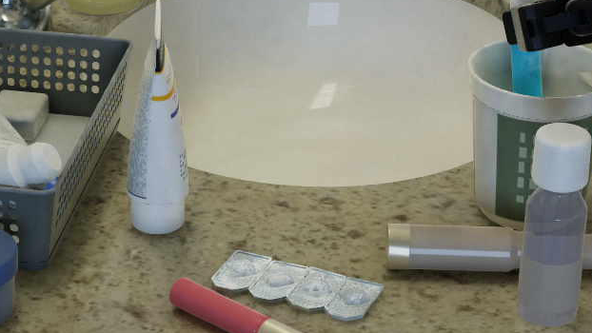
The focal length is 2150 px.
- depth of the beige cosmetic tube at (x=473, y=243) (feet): 4
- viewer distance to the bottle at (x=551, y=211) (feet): 4
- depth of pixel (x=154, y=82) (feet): 4
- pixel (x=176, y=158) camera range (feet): 4
